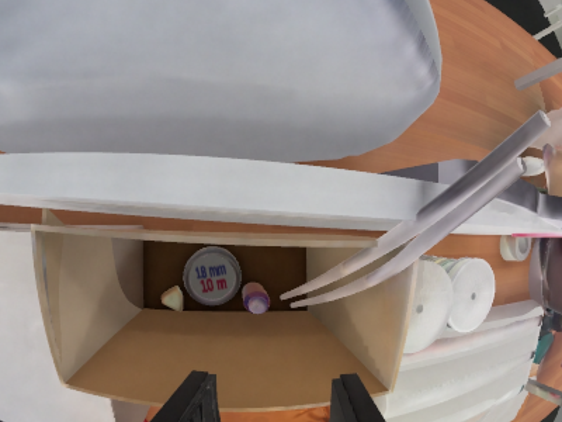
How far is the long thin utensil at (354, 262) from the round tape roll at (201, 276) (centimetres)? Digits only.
18.6
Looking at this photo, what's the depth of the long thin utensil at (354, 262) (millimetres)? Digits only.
137
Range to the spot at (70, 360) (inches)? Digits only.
4.4
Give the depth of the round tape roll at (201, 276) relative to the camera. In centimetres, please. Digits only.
27.3
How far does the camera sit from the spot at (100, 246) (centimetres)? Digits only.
17.8
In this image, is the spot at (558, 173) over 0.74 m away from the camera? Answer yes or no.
no
